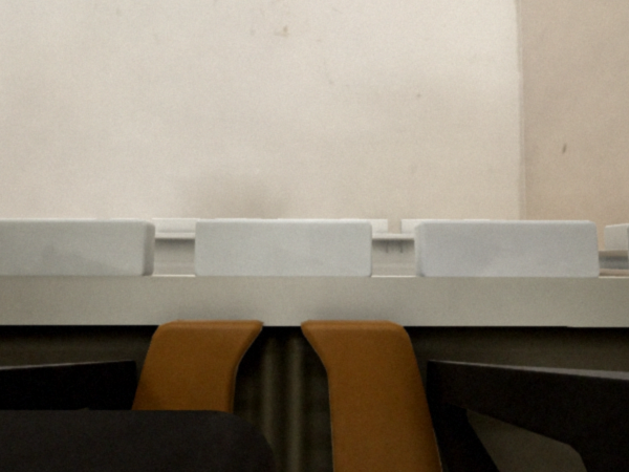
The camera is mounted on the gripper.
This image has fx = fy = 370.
The camera's distance to the point at (4,238) comes out to 0.11 meters.
The Euclidean distance from the point at (4,238) to the point at (166,29) measures 0.47 meters.
The distance from the camera to the point at (166,29) is 0.48 meters.
The Euclidean distance from the point at (511,131) to the point at (264,205) measures 0.35 meters.
Between the point at (511,131) and the point at (323,282), the one that comes first in depth is the point at (323,282).
The distance from the camera to the point at (264,205) is 0.48 meters.
